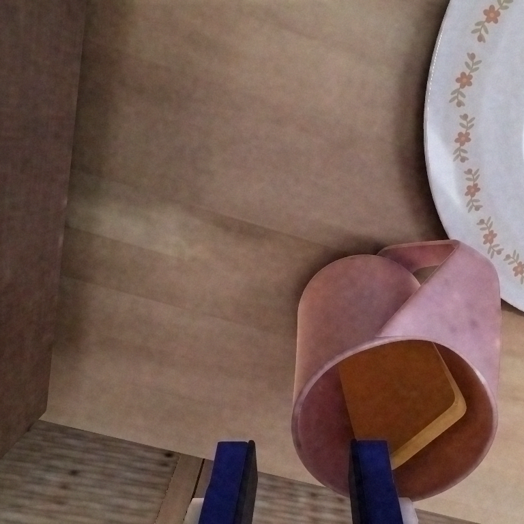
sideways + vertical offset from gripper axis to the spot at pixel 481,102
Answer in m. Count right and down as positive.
[0.089, -0.114]
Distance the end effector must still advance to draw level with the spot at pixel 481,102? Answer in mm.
111
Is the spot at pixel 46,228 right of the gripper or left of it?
left
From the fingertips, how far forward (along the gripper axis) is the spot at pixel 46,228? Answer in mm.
66
